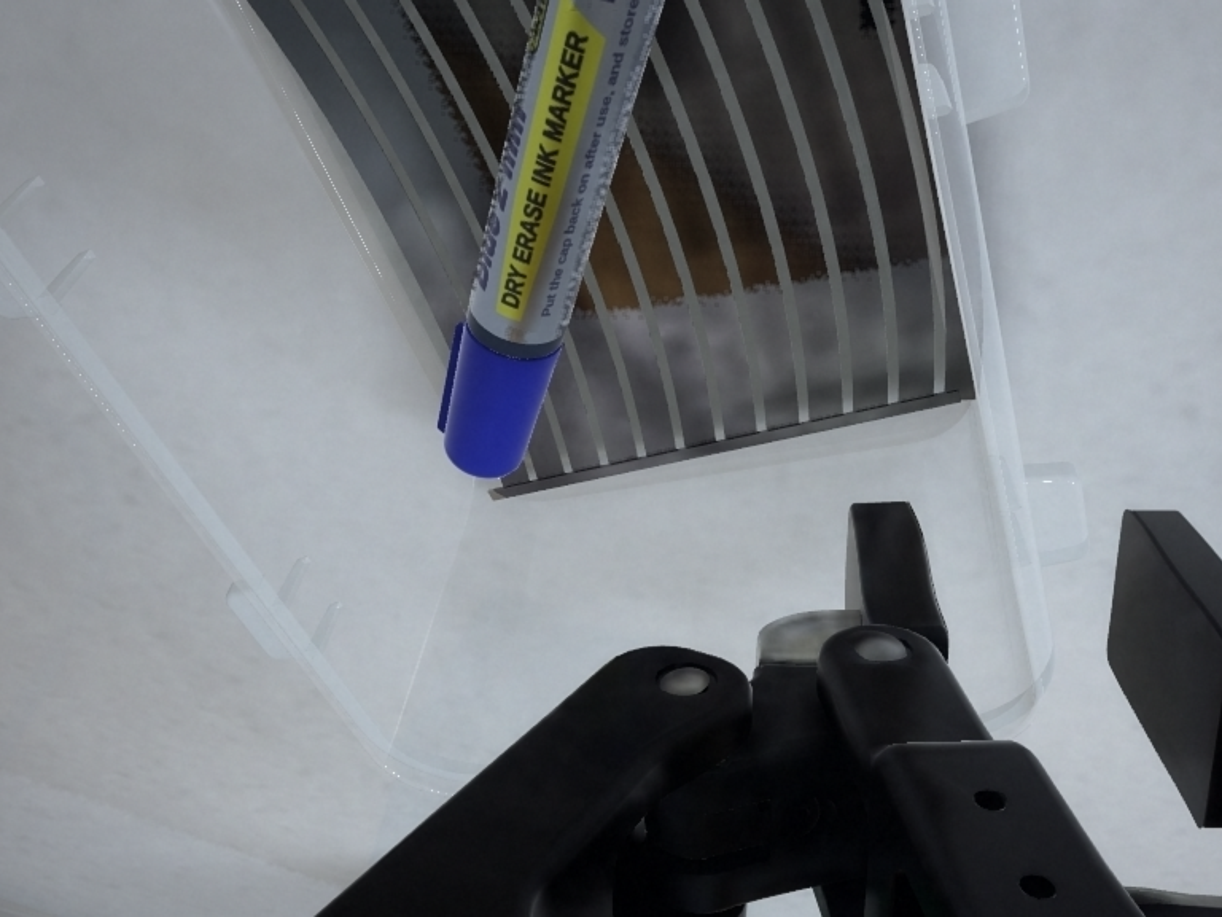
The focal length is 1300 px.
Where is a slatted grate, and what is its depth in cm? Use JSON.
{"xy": [775, 363], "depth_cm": 25.5}
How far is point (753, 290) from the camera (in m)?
0.24
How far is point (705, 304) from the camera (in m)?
0.25
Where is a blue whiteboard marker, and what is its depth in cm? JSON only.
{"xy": [584, 51], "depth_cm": 19.3}
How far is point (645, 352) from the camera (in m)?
0.26
